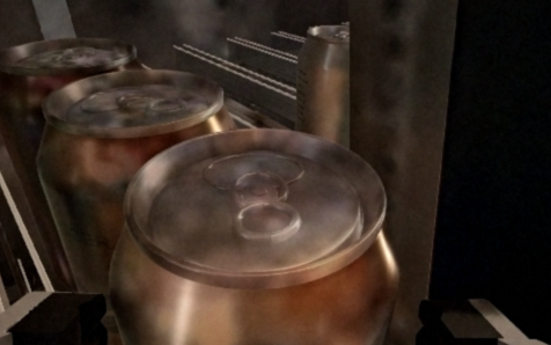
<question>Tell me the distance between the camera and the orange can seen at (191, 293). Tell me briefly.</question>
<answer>Roughly 63 mm.</answer>
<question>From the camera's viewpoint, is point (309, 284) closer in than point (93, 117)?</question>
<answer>Yes.</answer>
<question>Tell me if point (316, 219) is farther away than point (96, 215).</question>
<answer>No.</answer>
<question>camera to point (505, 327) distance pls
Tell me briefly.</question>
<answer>It's about 73 mm away.</answer>
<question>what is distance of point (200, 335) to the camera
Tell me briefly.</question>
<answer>63 mm or so.</answer>
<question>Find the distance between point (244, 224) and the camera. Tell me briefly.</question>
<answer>About 75 mm.</answer>
